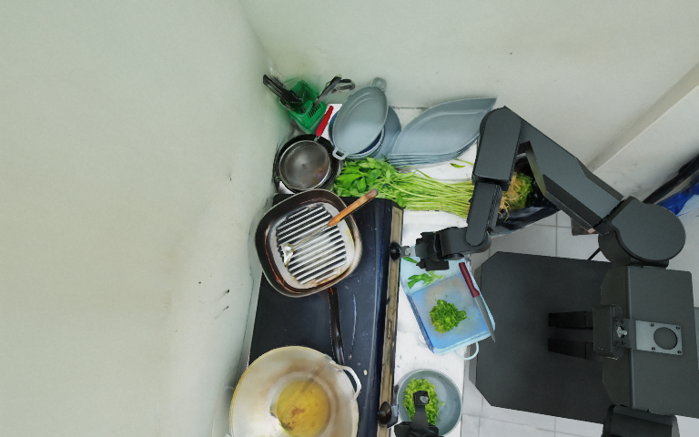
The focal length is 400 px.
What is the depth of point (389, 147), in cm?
121.1
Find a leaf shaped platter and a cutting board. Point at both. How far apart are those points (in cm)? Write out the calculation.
Leaf shaped platter: pixel (425, 129), depth ≈ 118.2 cm
Cutting board: pixel (420, 299), depth ≈ 110.0 cm
Gap across the image ≈ 48.7 cm
Depth gap = 118.2 − 110.0 = 8.2 cm
Distance = √(gap across the image² + depth gap²) = √(48.7² + 8.2²) = 49.4 cm
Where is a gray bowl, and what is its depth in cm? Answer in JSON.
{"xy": [450, 399], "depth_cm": 104.0}
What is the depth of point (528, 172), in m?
1.594
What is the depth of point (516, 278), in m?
1.630
